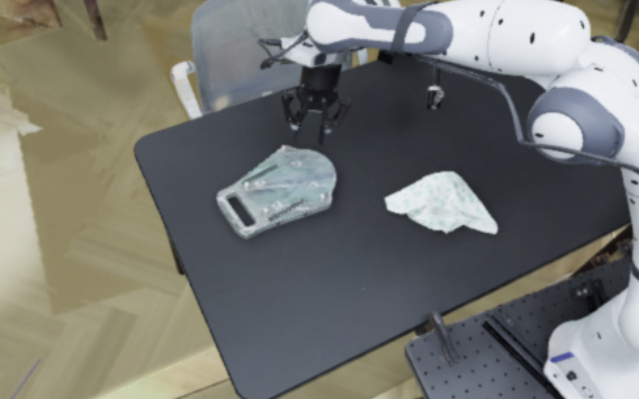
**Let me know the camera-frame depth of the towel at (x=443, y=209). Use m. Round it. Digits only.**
1.4

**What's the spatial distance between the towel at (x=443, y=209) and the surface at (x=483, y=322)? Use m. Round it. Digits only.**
0.3

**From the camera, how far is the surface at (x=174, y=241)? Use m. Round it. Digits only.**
1.3

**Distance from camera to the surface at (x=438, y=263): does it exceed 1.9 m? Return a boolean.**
false

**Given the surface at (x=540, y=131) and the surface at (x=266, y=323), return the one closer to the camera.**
surface at (x=540, y=131)

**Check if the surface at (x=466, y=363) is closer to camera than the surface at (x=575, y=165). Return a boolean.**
true

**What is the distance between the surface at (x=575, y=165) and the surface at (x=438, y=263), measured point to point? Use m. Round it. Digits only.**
0.5

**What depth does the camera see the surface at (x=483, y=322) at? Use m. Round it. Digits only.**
1.2

